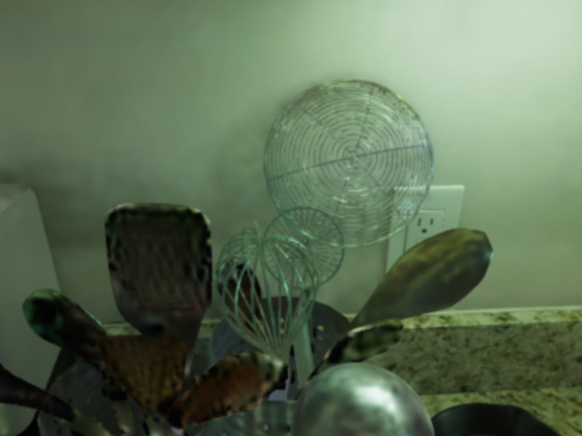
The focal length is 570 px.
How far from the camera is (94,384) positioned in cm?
44.6

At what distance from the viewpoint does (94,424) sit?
40.9cm

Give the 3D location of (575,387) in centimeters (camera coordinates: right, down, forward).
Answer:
(32.3, 19.4, 64.5)

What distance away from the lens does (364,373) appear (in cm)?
33.4

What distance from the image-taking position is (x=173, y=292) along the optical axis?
401 mm

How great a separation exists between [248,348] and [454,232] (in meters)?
0.224

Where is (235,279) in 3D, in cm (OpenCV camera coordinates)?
(-4.2, 4.6, 42.3)

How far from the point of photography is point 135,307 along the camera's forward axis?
40.8 cm

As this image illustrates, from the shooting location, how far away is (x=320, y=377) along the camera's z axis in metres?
0.343

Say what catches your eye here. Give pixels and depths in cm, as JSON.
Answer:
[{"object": "round wire skimmer", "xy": [425, 193], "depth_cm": 46.0}, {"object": "wooden spatula", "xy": [161, 386], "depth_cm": 38.7}, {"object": "whisk", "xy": [258, 238], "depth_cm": 36.6}]

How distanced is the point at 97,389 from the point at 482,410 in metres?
0.379

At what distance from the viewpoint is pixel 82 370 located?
1.416 ft

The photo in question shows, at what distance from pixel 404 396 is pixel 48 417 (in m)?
0.249

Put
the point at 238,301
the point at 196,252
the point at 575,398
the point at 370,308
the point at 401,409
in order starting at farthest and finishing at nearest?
the point at 575,398, the point at 238,301, the point at 370,308, the point at 196,252, the point at 401,409

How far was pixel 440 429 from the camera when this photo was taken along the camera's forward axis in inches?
22.44

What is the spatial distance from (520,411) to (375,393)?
330mm

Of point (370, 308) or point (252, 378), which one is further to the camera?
point (370, 308)

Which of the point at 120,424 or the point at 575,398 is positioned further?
the point at 575,398
